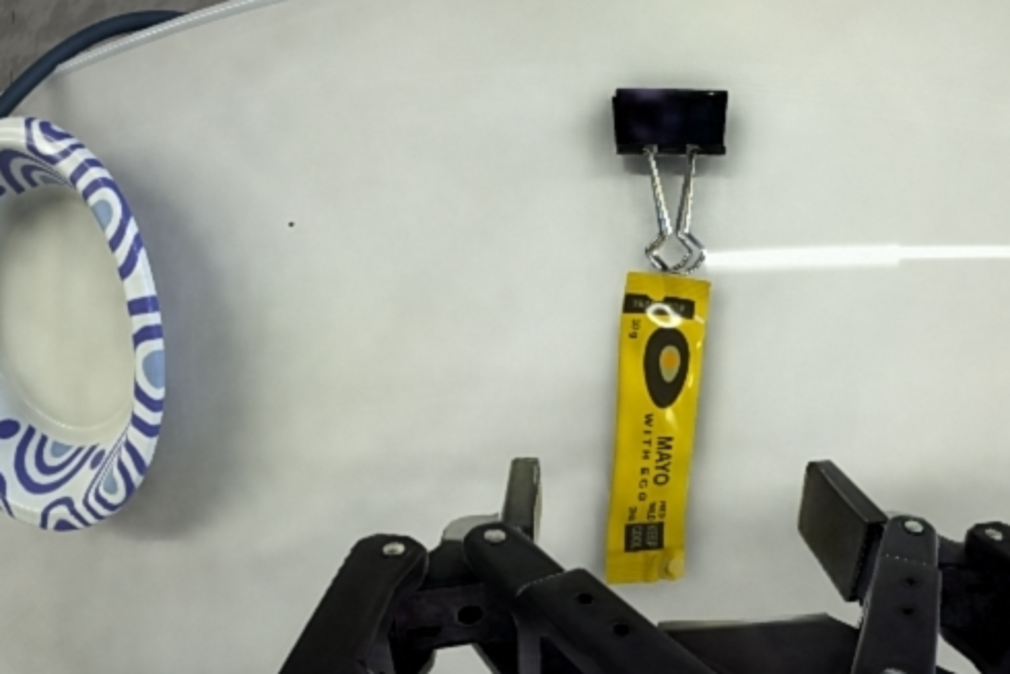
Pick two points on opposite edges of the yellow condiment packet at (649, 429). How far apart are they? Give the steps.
True size ≈ 2.5 cm
Edges: (616, 427), (694, 434)
Size in pixels = √((694 − 616)² + (434 − 427)²) = 78 px
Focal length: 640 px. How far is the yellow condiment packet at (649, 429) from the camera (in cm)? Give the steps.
Depth = focal length × true size ÷ size in pixels = 640 × 2.5 ÷ 78 = 20.5 cm
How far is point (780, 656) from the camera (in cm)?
8.6
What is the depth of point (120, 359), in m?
0.196
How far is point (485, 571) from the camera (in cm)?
10.5
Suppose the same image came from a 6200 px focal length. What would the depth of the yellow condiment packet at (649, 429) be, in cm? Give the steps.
Depth = focal length × true size ÷ size in pixels = 6200 × 2.5 ÷ 78 = 198.7 cm
